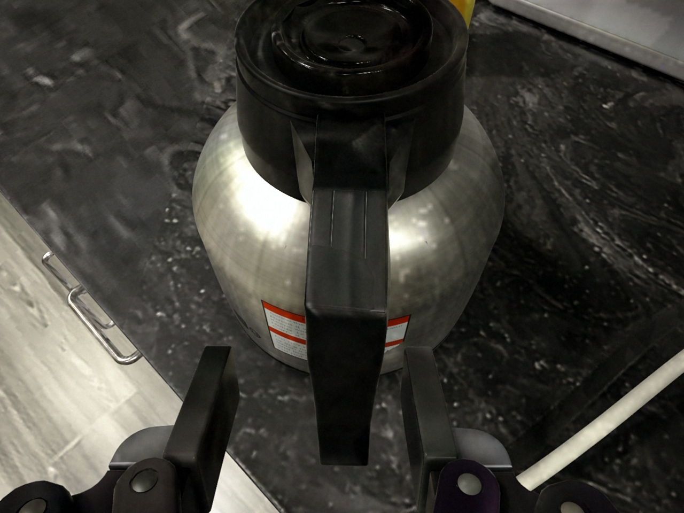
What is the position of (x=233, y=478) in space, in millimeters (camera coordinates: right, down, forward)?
(-233, 478, 995)

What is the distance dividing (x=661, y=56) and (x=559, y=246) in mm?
254

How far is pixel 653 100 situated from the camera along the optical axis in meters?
0.420

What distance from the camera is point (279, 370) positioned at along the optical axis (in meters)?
0.275

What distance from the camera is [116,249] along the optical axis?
12.79 inches

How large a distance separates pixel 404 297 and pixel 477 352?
0.109 m

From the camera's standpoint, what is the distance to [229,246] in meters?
0.205

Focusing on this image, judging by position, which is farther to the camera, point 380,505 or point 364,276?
point 380,505

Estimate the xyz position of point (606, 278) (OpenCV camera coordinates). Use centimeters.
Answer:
(17.9, 1.5, 31.2)

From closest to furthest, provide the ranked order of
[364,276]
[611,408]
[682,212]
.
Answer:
[364,276] < [611,408] < [682,212]

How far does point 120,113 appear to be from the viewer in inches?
16.09

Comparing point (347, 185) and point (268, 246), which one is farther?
point (268, 246)

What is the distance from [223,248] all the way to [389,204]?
0.265 ft

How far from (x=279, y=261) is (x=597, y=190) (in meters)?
0.282

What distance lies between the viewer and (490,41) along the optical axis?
0.474 metres

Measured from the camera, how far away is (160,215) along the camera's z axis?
1.125 ft

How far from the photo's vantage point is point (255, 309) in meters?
0.224

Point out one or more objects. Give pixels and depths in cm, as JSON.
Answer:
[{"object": "drawer handle", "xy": [133, 359], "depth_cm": 40.8}, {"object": "silver coffee pot", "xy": [306, 210], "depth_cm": 19.0}]
